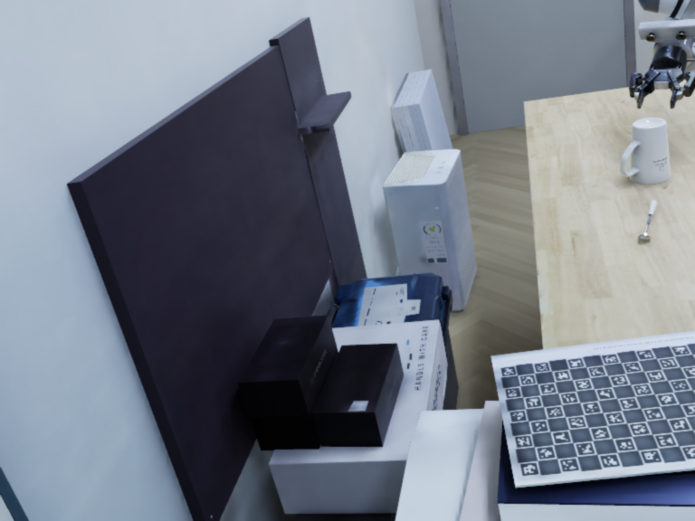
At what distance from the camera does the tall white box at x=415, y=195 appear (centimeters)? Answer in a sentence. I'd say 243 cm.
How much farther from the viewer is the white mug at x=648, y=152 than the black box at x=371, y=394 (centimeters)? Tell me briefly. About 34 cm further away.
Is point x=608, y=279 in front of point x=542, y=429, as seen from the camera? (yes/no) No.
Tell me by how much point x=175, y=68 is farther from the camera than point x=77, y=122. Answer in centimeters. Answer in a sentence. It's 28 cm farther away.
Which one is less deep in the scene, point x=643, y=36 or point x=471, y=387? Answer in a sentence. Point x=643, y=36 sits closer.
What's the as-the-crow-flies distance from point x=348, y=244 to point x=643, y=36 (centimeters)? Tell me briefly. Roughly 92 cm.
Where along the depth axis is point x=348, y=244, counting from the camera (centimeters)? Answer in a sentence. The depth is 211 cm.
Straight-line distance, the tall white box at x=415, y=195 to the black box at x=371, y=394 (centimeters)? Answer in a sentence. They're about 128 cm apart.
